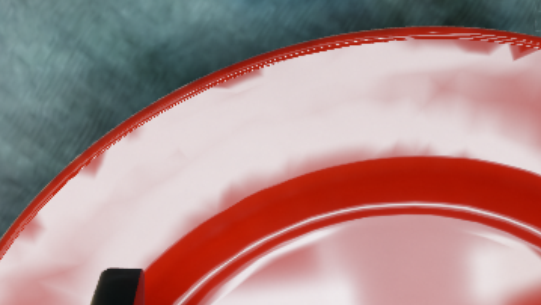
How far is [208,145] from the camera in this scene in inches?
8.47

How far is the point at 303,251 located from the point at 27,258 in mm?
72

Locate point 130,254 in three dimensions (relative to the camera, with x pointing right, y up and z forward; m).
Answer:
(-0.035, -0.025, 0.225)

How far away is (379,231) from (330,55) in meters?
0.058

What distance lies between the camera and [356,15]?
0.230 meters

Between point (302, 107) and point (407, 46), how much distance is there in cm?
2.9

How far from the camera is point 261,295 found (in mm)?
244

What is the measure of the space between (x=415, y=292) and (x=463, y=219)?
0.078 feet

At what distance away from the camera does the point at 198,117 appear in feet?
0.691

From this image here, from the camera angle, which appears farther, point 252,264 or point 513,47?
point 252,264

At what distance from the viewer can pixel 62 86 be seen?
23.1 cm

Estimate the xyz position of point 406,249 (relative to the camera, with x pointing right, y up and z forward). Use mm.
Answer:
(37, -26, 244)

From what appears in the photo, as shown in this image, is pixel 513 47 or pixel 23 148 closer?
pixel 513 47

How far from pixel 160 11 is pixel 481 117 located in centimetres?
8.4

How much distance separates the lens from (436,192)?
23.8cm

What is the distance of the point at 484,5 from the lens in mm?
232

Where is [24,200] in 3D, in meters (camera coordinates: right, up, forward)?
(-0.065, -0.012, 0.237)

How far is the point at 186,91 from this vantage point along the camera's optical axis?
0.207 m

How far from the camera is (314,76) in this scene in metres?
0.210

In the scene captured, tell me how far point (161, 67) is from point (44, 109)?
0.106 ft
